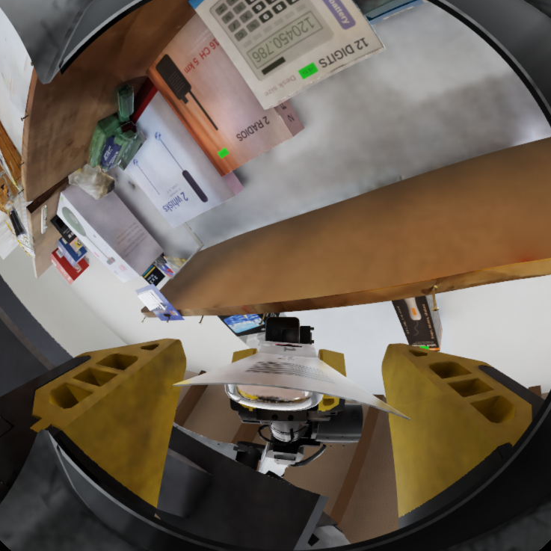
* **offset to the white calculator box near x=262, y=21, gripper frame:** left: 3.1 cm / up: 22.2 cm / forward: 24.3 cm
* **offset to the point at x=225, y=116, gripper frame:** left: 9.8 cm / up: 11.4 cm / forward: 34.9 cm
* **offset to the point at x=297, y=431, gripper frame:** right: 1.9 cm / down: 24.8 cm / forward: 10.1 cm
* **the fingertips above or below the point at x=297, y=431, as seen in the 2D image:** above
